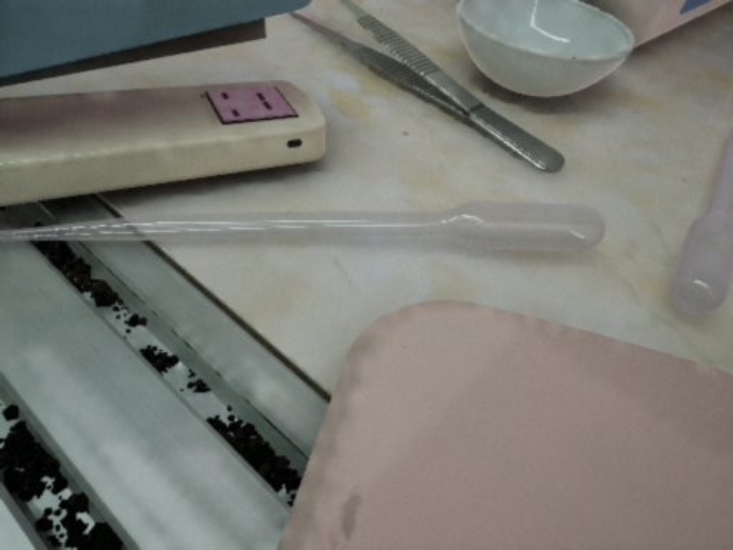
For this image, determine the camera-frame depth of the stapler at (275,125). 14.8 cm
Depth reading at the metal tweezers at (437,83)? 19.1 cm
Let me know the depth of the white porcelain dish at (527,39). 23.0 cm
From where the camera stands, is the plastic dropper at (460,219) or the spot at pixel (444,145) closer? the plastic dropper at (460,219)
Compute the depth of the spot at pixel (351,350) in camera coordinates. 8.0 cm
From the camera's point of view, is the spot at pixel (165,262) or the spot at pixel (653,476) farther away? the spot at pixel (165,262)
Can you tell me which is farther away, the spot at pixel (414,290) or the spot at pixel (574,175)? the spot at pixel (574,175)
